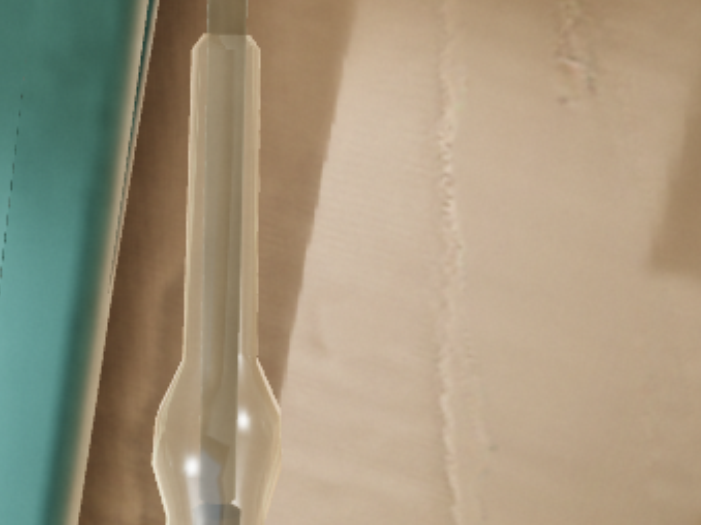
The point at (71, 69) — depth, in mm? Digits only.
114
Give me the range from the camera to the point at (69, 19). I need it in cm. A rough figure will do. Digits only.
11
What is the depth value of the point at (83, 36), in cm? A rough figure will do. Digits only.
11
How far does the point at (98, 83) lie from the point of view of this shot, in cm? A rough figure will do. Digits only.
12
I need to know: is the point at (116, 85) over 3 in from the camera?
yes
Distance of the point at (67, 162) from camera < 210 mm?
yes
